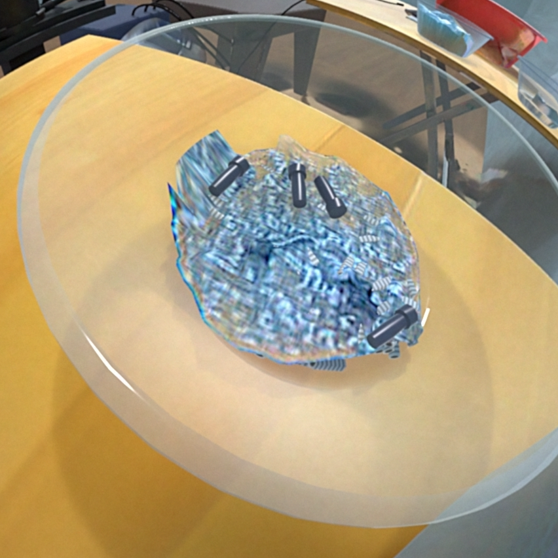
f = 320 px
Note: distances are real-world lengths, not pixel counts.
The distance separating the spot at pixel (397, 279) and the spot at pixel (327, 333) is roughly 0.03 m.
The distance separating the spot at pixel (222, 288) and the spot at pixel (277, 10) is roughly 0.89 m.
The image puts the spot at pixel (222, 288) at a depth of 0.08 m.
When the spot at pixel (277, 10) and the spot at pixel (327, 333) are compared by camera distance, the farther is the spot at pixel (277, 10).
As far as I can tell, the spot at pixel (333, 308) is 0.09 m from the camera.
From where the picture was taken, the spot at pixel (334, 307) is about 0.09 m away.
In this image, the depth of the spot at pixel (397, 279) is roughly 0.10 m.
